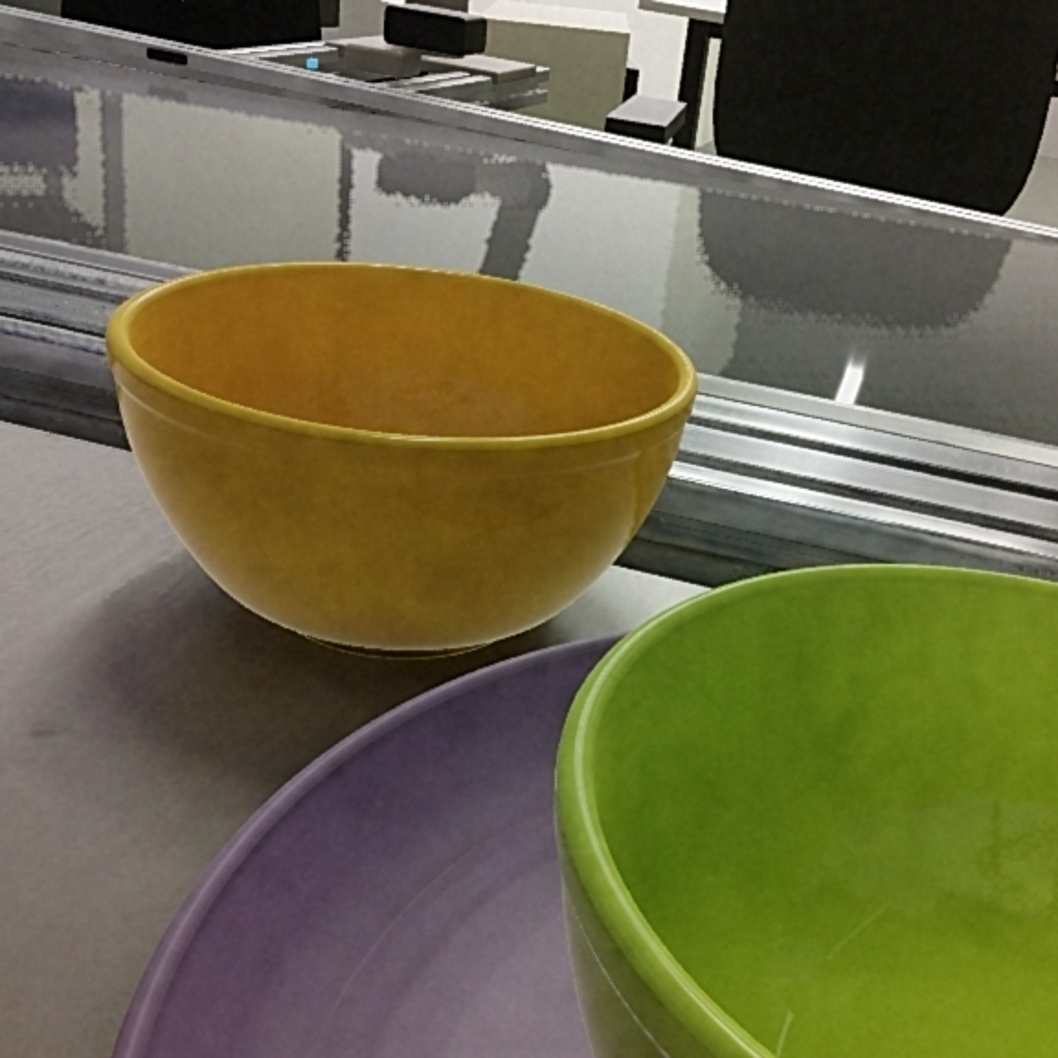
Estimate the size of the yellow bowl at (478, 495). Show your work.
True span ~ 9.4 cm
Edge pixels: (127, 431), (660, 491)
Span in the image = sqrt((660 - 127)**2 + (491 - 431)**2) = 536 px
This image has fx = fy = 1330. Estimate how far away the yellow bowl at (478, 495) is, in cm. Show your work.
Depth = focal length * true span / span in the image = 1330 * 9.4 / 536 = 23.3 cm
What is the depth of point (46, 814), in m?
0.20
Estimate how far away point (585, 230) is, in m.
0.65
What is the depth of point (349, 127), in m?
0.82
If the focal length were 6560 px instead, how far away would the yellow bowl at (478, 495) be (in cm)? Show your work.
Depth = focal length * true span / span in the image = 6560 * 9.4 / 536 = 115.0 cm
